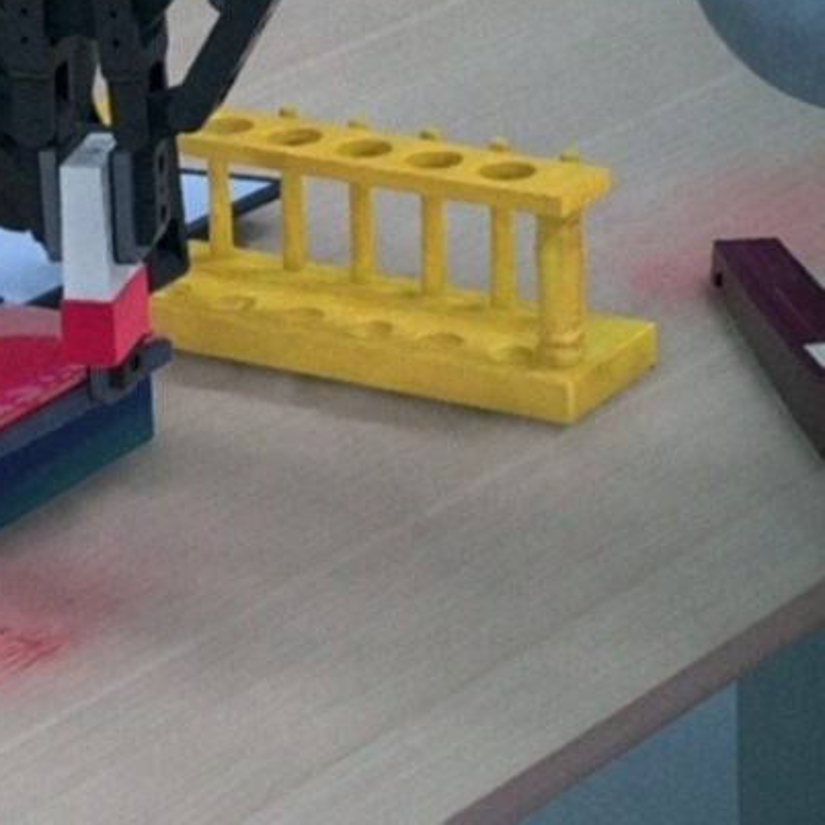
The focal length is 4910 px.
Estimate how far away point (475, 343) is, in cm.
187.0
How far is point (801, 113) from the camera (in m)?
2.172
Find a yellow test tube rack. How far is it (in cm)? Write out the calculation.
Pixel: (520, 372)
Edges: (391, 389), (437, 131)
Apparent size = √((437 - 391)² + (389 - 131)²) = 262 px
Actual size ≈ 10.6 cm
Depth = focal length · actual size / apparent size = 4910 · 10.6 / 262 = 198.6 cm
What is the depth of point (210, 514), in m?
1.768
